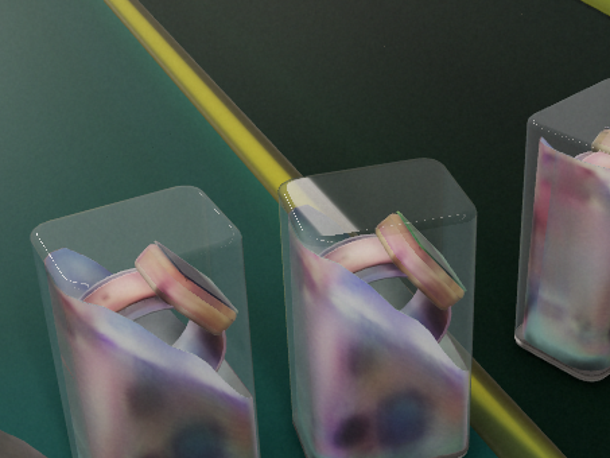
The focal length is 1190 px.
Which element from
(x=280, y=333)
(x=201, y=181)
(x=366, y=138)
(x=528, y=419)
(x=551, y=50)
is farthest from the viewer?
(x=551, y=50)

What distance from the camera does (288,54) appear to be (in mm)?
947

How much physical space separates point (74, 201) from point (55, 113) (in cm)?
13.3

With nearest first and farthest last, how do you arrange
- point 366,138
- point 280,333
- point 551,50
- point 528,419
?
point 528,419 → point 280,333 → point 366,138 → point 551,50

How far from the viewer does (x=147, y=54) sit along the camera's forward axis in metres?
0.948

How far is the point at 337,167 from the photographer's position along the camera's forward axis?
2.567 ft

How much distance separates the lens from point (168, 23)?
1.015m

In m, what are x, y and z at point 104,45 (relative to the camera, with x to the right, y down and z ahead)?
(-0.161, -0.148, 0.969)

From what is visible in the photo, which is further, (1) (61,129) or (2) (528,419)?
(1) (61,129)

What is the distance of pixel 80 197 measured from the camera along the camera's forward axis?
0.755 metres

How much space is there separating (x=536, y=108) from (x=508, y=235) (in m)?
0.176

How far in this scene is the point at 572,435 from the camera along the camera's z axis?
0.549 meters

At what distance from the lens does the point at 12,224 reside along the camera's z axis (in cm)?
73.0

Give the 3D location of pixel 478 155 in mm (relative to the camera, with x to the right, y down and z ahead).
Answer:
(115, -49, 789)

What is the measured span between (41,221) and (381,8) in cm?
41.4

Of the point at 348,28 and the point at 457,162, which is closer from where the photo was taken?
the point at 457,162

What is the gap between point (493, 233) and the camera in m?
0.704

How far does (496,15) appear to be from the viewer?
1002 mm

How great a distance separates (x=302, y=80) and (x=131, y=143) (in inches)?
6.11

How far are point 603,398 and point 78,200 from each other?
13.87 inches

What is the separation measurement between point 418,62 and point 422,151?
0.149 m

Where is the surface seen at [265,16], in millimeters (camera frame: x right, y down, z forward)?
(-33, -180, 1019)

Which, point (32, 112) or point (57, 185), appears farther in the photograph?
point (32, 112)
